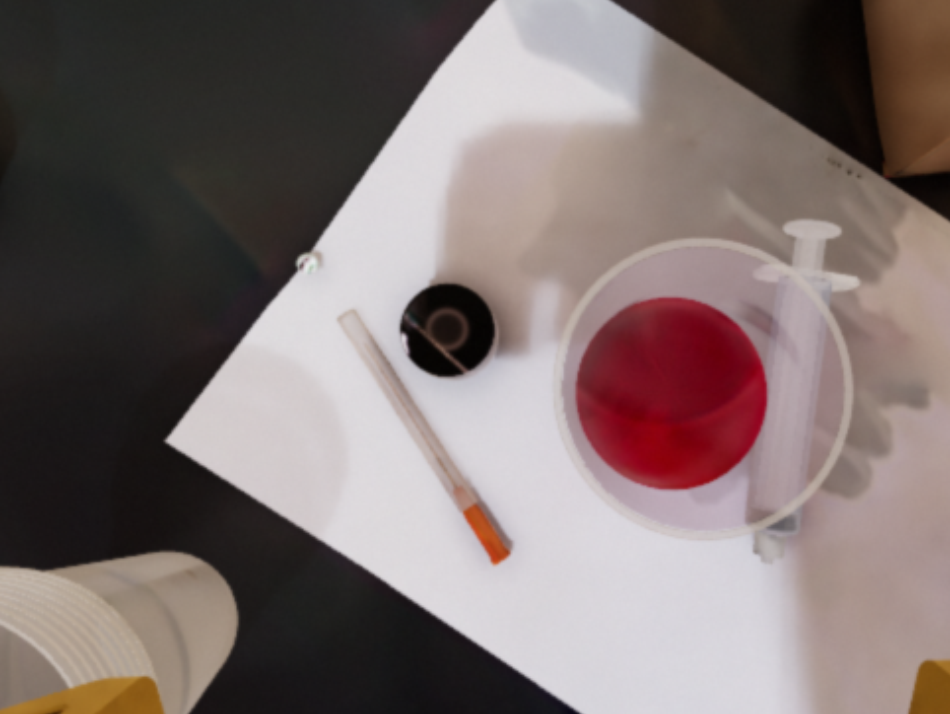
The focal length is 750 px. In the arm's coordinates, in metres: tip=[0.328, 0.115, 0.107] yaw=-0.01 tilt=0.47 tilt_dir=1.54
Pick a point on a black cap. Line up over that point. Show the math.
Black cap: pixel (456, 330)
Where the gripper would land: (538, 514)
Error right in the picture ≈ -0.026 m
Error up in the picture ≈ 0.061 m
Picture right, in the arm's axes = (cos(yaw), sin(yaw)) = (cos(-0.01), sin(-0.01)) = (1.000, -0.010)
Picture up, in the arm's axes = (-sin(yaw), cos(yaw)) = (0.010, 1.000)
Move = error right × picture right + error up × picture up = -0.026 × (1.000, -0.010) + 0.061 × (0.010, 1.000) = (-0.025, 0.061) m
New position = tip + move = (0.328, 0.115) + (-0.025, 0.061) = (0.303, 0.176) m
Length of the move = √((-0.025)² + 0.061²) = 0.066 m
Already lined up (within 0.02 m)? 0.066 ≥ 0.02, so no
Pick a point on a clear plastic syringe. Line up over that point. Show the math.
Clear plastic syringe: pixel (813, 249)
Where the gripper would land: (538, 514)
Error right in the picture ≈ 0.093 m
Error up in the picture ≈ 0.089 m
Picture right, in the arm's axes = (cos(yaw), sin(yaw)) = (cos(-0.01), sin(-0.01)) = (1.000, -0.010)
Picture up, in the arm's axes = (-sin(yaw), cos(yaw)) = (0.010, 1.000)
Move = error right × picture right + error up × picture up = 0.093 × (1.000, -0.010) + 0.089 × (0.010, 1.000) = (0.094, 0.088) m
New position = tip + move = (0.328, 0.115) + (0.094, 0.088) = (0.422, 0.203) m
Length of the move = √(0.094² + 0.088²) = 0.129 m
Already lined up (within 0.02 m)? 0.129 ≥ 0.02, so no
